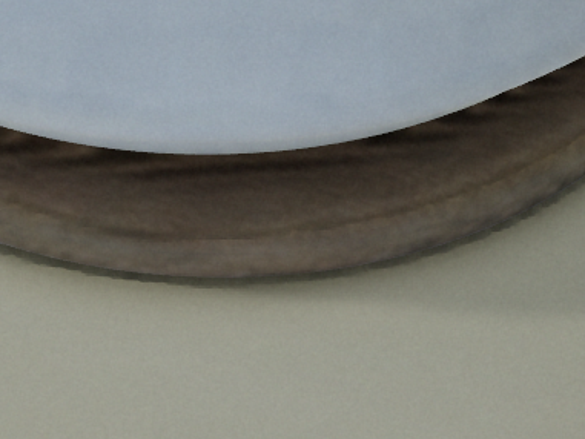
Out of pixel 132,62 and pixel 525,286, closest to the camera is pixel 132,62.
Pixel 562,26 appears at a camera distance of 171 millimeters.
Relative to the camera, pixel 195,244 sits at a depth of 187 millimeters.
Between pixel 310,132 and pixel 525,286, the distance is 47 millimeters.
Pixel 392,287 sits 196 millimeters from the camera.
